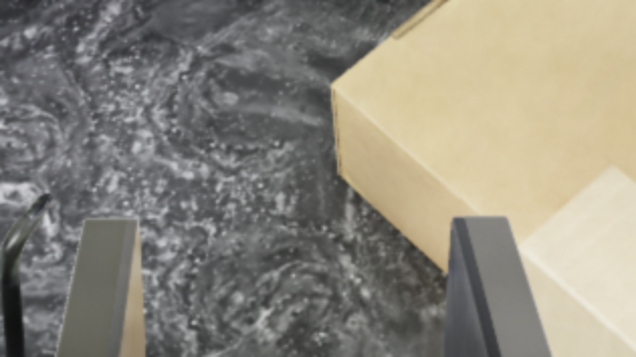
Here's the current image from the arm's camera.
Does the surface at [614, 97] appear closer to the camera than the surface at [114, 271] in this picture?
No

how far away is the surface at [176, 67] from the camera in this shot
30.7 inches

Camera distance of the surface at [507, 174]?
24.9 inches

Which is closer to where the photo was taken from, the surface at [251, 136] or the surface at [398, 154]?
The surface at [398, 154]

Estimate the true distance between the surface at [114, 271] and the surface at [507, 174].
19.2 inches

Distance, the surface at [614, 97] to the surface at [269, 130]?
7.6 inches

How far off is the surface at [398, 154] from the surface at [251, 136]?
4.9 inches

